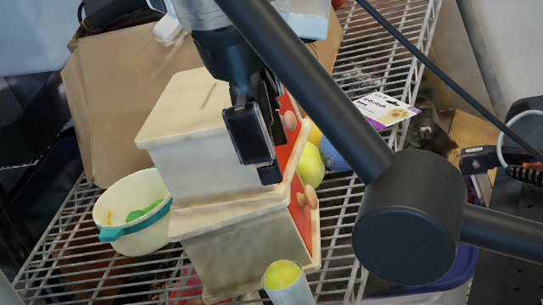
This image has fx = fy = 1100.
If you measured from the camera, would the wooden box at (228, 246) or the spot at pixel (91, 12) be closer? wooden box at (228, 246)
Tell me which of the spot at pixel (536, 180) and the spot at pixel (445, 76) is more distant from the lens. spot at pixel (536, 180)
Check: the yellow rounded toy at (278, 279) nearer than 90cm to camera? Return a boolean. false
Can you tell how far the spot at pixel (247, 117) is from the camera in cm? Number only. 100.4
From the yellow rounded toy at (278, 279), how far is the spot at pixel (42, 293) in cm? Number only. 107.2
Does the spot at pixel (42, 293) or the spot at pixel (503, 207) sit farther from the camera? spot at pixel (42, 293)
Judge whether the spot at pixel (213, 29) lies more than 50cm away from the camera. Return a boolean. true
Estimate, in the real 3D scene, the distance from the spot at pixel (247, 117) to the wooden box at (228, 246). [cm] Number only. 32.0
